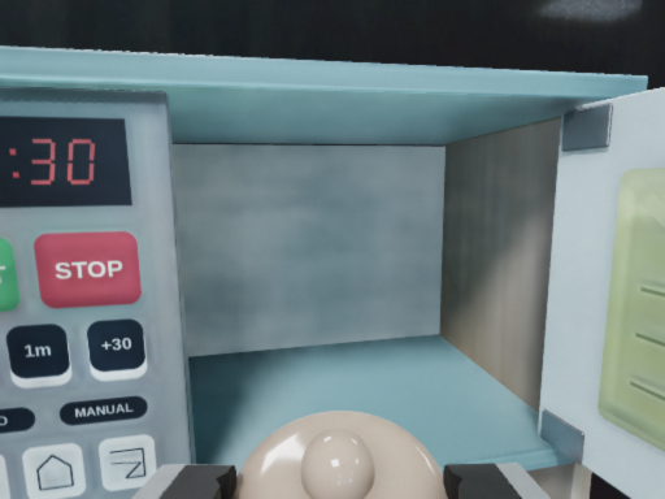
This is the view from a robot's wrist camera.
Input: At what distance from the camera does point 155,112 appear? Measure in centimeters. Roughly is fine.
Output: 11 cm, roughly.
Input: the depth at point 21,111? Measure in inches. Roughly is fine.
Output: It's 4 in away.
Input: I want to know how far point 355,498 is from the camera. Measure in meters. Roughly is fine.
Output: Looks like 0.07 m.
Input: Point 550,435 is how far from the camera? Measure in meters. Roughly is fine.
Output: Around 0.15 m.
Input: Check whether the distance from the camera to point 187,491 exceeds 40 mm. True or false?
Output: true
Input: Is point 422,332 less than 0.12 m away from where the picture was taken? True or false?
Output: false
